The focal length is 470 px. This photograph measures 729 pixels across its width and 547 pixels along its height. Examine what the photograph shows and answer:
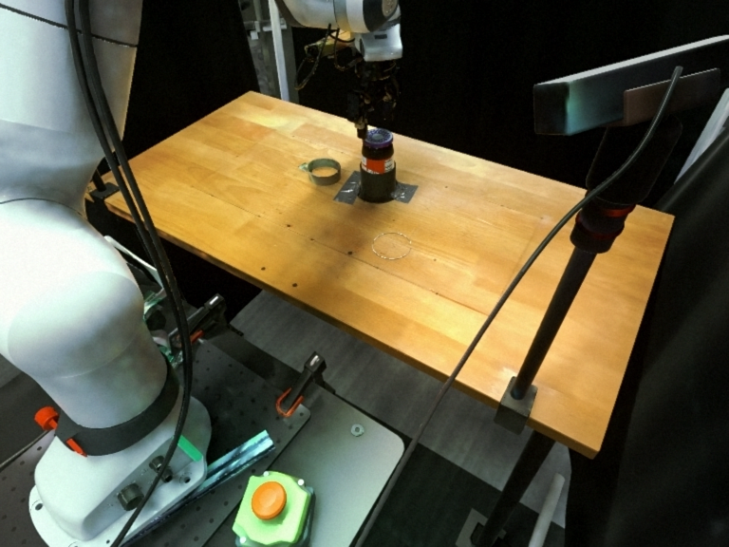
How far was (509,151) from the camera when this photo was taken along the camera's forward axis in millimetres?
1402

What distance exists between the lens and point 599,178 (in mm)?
406

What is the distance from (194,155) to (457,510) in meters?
1.256

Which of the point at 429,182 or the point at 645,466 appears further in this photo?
the point at 429,182

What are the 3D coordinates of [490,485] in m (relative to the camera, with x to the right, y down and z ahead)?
(0.388, 0.655, 1.442)

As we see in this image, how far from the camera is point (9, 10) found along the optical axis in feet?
0.928

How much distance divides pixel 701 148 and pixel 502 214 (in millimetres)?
466

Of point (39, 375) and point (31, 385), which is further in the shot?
point (31, 385)

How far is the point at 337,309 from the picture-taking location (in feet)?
2.741

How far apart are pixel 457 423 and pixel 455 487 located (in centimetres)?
21.4

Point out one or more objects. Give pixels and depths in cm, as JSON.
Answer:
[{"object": "black holder", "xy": [390, 186], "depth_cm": 103.8}, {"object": "hollow ring", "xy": [320, 180], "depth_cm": 108.1}, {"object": "stop button", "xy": [273, 495], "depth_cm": 54.6}, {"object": "dark jar", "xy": [377, 156], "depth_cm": 97.7}]

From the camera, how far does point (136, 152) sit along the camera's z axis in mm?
1263

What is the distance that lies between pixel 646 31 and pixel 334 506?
1149 mm

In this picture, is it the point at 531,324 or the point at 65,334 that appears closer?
the point at 65,334

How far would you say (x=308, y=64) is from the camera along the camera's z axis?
1582 mm

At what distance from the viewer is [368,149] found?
0.977 m

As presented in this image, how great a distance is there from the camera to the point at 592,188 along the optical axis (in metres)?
0.417

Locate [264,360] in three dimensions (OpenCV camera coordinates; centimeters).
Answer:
(-16.8, 14.6, 78.3)
